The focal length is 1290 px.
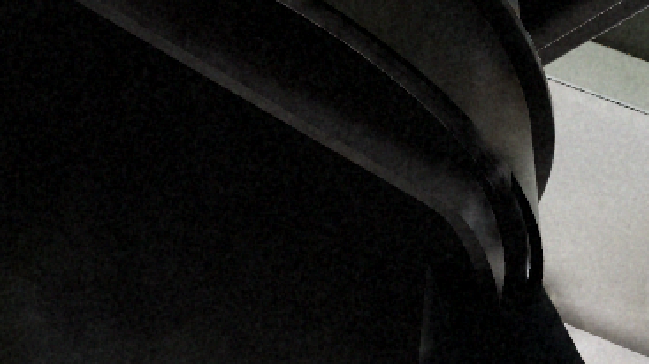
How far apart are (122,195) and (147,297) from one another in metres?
0.02

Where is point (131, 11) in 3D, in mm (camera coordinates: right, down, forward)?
(-17, -15, 114)

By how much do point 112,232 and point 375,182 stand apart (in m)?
0.05

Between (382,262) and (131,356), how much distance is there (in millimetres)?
50

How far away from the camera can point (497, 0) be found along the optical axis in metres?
0.14

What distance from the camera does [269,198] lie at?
0.746ft

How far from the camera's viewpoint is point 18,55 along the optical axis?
241 millimetres

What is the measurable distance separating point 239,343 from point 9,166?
0.06 meters

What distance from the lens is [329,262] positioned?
215 mm

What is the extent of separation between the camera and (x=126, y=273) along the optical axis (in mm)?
231

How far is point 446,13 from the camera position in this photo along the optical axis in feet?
0.43

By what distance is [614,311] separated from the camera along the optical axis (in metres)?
1.19

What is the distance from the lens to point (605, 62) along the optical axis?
86.9 cm

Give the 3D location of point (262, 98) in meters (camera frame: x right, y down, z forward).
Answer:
(-0.006, -0.008, 0.121)

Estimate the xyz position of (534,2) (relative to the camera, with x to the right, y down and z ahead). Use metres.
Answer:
(0.032, -0.027, 0.198)

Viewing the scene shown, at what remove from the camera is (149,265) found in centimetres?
23.1
